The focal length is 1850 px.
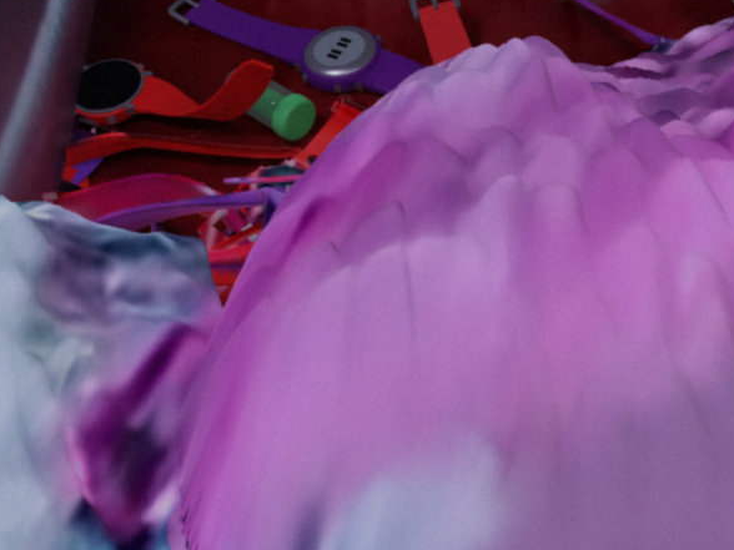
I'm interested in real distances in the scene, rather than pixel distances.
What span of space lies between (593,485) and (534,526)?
1.6cm

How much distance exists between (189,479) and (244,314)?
0.049 m

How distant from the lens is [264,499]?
0.429 metres

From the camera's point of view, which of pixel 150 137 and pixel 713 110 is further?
pixel 150 137

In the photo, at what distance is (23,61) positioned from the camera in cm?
73.4

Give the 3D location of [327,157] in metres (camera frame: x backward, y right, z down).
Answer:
(-0.513, -0.011, -0.033)

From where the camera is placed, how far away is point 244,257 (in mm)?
577

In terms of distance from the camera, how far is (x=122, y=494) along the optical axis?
1.477 feet

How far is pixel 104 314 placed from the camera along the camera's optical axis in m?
0.500

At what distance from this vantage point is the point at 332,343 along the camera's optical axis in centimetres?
45.0

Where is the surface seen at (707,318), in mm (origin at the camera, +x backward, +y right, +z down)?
(-430, 79, 10)

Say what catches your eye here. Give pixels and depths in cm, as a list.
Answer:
- purple toy watch [321,66]: 79.2 cm
- red watch [124,80]: 80.8 cm

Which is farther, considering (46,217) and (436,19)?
(436,19)

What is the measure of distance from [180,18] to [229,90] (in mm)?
95

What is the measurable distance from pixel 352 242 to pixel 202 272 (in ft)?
0.197

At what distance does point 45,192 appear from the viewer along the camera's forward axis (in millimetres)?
725

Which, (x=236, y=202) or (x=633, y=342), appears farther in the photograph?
(x=236, y=202)

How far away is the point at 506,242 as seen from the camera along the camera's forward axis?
1.512 feet
